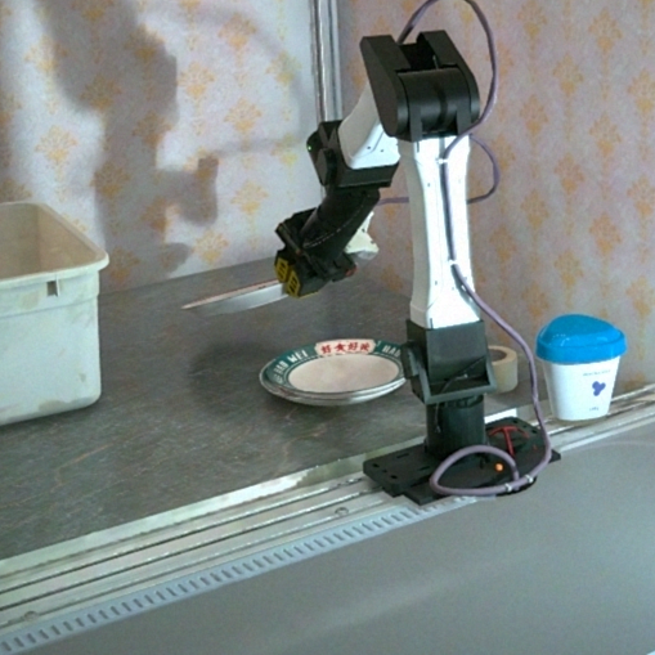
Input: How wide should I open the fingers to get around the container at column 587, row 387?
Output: 0.07 m
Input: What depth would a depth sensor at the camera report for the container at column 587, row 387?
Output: 1.74 m
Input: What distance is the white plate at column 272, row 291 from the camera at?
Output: 1.97 m
